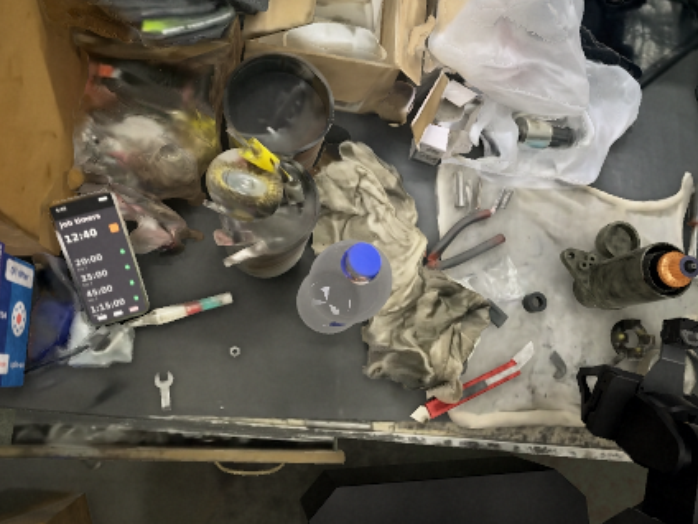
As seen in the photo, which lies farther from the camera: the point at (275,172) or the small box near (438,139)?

The small box near (438,139)

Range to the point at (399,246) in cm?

68.8cm

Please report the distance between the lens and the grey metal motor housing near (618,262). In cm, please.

67.7cm

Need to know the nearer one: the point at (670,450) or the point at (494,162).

The point at (670,450)

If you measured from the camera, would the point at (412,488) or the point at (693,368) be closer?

The point at (693,368)

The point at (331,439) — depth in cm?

78.4cm

